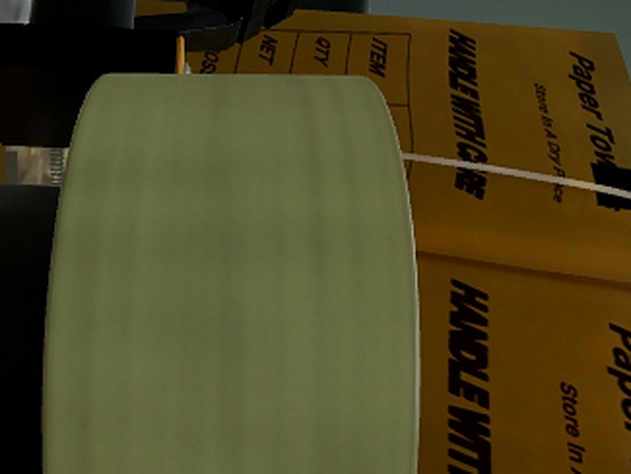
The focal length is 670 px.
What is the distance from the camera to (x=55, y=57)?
0.172 metres

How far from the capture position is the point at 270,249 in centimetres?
8.8

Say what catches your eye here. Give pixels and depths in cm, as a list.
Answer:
- pale yellow tape roll [294, 453]: 8.3 cm

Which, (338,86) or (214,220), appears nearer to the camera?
(214,220)

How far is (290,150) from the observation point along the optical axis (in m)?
0.097

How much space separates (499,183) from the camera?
3.247 feet

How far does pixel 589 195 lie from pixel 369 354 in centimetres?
97.0

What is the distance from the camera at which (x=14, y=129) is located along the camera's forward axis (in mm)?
204

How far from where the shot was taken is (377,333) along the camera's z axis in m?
0.086

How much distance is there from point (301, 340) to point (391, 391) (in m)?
0.013

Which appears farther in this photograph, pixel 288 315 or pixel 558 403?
pixel 558 403

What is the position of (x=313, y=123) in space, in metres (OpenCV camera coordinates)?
(-0.001, -0.017, 0.102)

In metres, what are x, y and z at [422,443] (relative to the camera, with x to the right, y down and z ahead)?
(0.118, 0.233, 0.771)

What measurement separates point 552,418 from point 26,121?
0.746 metres

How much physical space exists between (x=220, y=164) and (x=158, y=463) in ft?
0.136

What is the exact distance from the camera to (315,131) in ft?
0.329

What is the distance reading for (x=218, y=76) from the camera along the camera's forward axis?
118 mm

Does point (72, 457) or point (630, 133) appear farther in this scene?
point (630, 133)
